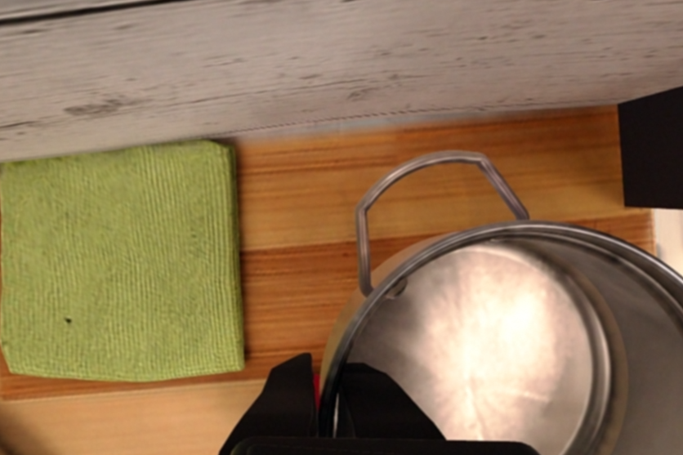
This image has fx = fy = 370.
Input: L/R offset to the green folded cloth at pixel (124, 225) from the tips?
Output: 8.3 cm to the left.
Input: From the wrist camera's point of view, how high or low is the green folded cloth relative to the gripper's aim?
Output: 3.8 cm up.
